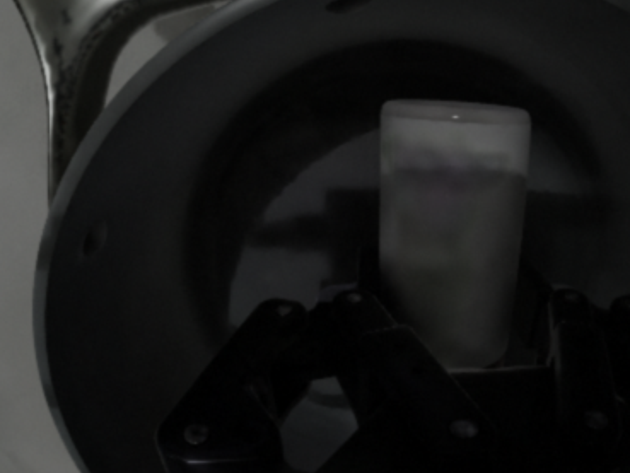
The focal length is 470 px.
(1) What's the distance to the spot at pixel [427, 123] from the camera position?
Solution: 4.6 inches.
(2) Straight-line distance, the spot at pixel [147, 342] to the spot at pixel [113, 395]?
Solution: 1.1 inches.
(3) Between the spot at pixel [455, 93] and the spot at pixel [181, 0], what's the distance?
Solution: 4.7 inches.
